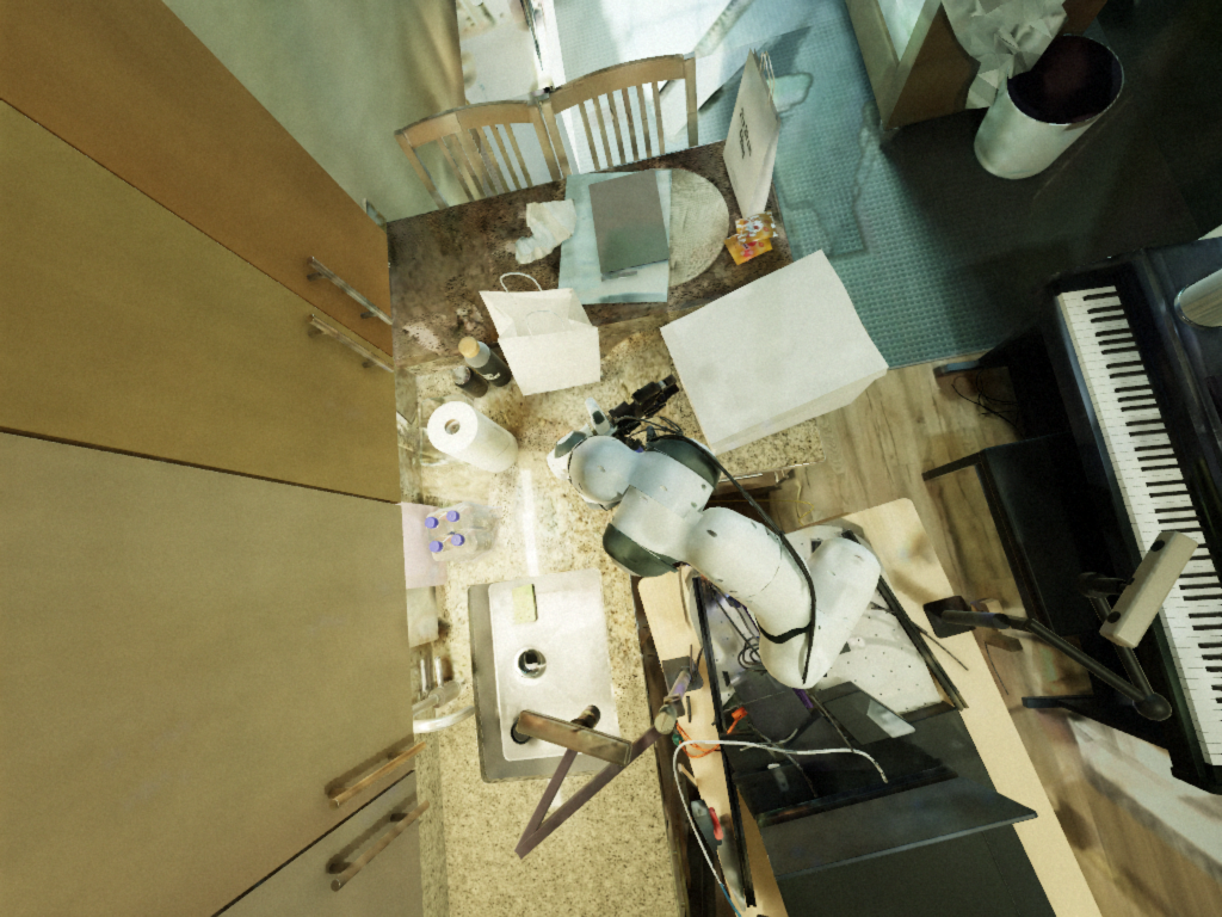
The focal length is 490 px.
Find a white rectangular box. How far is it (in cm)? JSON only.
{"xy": [789, 355], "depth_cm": 110.5}
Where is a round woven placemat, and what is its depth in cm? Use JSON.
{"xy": [698, 213], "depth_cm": 139.5}
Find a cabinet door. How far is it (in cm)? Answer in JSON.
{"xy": [71, 75], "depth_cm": 46.4}
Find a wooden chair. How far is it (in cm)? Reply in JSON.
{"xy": [477, 116], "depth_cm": 151.4}
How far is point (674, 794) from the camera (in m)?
1.511
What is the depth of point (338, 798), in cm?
57.3
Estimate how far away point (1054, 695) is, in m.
1.827
